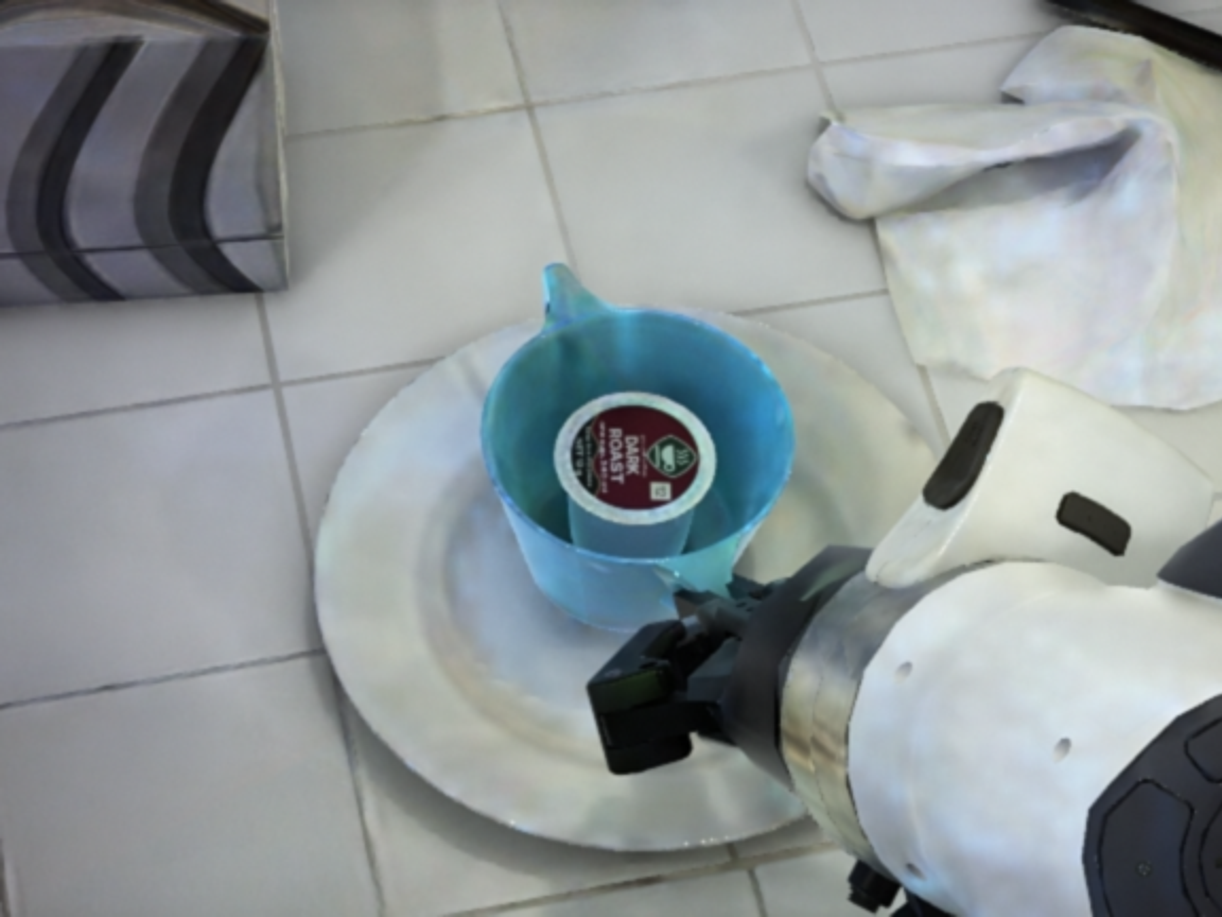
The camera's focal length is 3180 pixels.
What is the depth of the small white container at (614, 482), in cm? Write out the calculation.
Real span ≈ 4.8 cm
Opposite edges: (558, 475), (712, 475)
Span in the image = 712 - 558 = 154 px
Distance = focal length · real span / span in the image = 3180 · 4.8 / 154 = 99.1 cm
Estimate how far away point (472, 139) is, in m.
1.18
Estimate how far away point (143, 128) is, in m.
1.05
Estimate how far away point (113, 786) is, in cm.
100.7
